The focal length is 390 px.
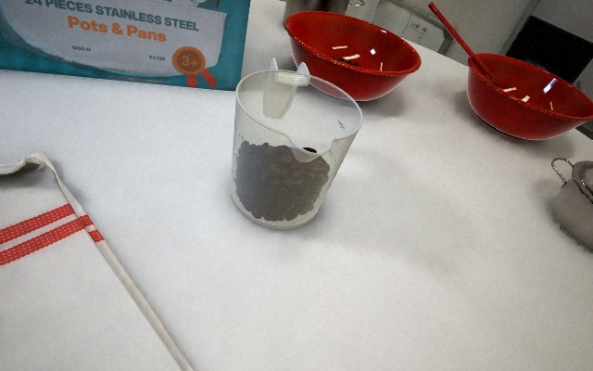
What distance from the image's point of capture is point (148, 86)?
37.5 cm

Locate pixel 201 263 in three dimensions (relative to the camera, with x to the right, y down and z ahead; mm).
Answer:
(-59, 49, 240)

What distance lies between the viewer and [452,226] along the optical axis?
324 mm

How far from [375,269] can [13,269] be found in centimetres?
21.5

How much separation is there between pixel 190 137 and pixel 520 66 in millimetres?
467

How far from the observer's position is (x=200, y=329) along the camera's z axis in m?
0.209

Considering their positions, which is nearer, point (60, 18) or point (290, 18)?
point (60, 18)

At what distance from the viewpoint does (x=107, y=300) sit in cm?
19.8

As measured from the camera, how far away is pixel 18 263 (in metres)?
0.204

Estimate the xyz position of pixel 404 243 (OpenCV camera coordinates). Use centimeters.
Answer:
(8.3, 4.4, 29.6)

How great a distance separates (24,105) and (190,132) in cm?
13.1

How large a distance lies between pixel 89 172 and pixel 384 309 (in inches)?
8.82

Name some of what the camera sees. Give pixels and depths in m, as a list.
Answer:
- red spoon [486, 72]: 0.486 m
- red bowl [541, 111]: 0.416 m
- clear cup [275, 127]: 0.299 m
- steel pot [576, 221]: 0.344 m

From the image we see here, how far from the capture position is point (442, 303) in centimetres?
26.1

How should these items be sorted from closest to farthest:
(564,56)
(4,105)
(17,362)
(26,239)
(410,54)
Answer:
1. (17,362)
2. (26,239)
3. (4,105)
4. (410,54)
5. (564,56)

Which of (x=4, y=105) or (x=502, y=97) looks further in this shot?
(x=502, y=97)

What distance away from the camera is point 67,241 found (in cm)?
21.8

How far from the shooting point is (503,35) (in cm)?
119.4
